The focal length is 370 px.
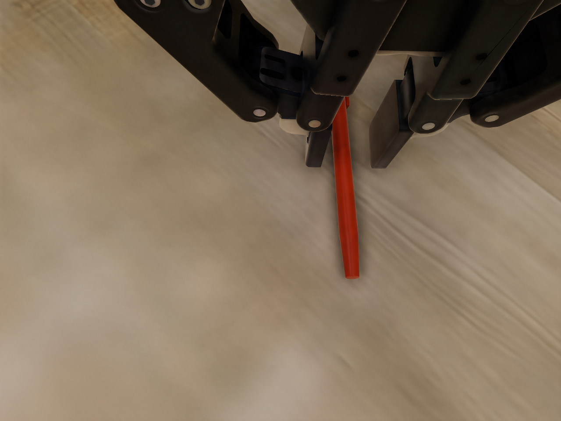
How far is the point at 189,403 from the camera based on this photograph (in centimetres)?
13.2

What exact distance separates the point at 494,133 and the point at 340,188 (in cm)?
8.9

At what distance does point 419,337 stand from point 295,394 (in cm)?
5.2

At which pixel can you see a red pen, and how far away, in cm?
(351,254), 14.9 cm

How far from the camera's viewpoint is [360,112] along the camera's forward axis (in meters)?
0.190

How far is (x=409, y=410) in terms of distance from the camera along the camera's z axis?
132mm

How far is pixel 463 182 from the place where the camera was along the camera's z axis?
172 mm

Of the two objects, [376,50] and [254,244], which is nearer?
[376,50]

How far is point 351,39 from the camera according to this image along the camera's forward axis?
80mm

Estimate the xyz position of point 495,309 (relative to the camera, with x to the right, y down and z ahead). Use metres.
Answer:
(0.086, 0.040, 0.147)

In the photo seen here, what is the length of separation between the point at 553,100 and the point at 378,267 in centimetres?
8.3

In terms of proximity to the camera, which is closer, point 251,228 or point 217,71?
point 217,71

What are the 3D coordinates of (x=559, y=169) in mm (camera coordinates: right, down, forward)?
(133, -20, 175)

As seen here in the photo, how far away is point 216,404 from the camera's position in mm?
132

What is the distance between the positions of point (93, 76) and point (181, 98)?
0.052 metres

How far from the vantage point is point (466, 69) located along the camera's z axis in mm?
89

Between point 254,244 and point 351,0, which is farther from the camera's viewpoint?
point 254,244

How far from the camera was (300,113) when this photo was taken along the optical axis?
11.7 cm
